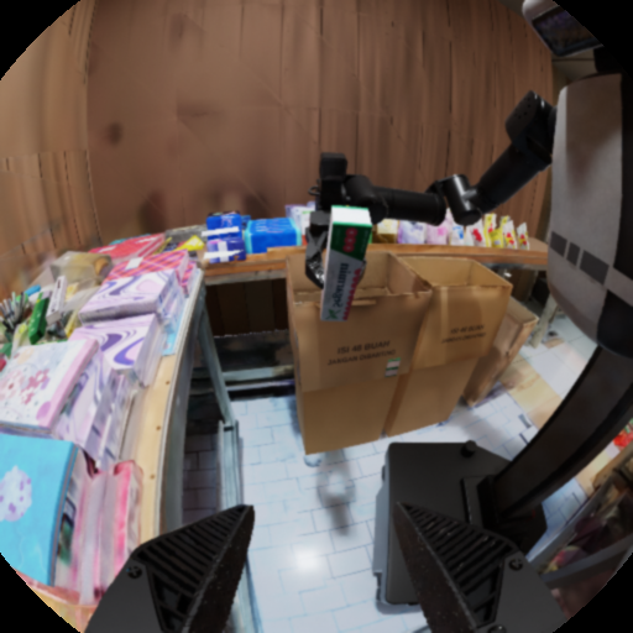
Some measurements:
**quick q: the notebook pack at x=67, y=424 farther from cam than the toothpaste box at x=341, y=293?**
no

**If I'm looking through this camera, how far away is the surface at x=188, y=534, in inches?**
2.4 in

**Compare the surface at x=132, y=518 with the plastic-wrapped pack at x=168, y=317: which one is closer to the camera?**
the surface at x=132, y=518

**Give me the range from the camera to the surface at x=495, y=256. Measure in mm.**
1104 mm

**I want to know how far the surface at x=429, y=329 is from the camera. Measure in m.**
0.828 m

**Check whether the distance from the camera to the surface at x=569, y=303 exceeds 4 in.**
yes

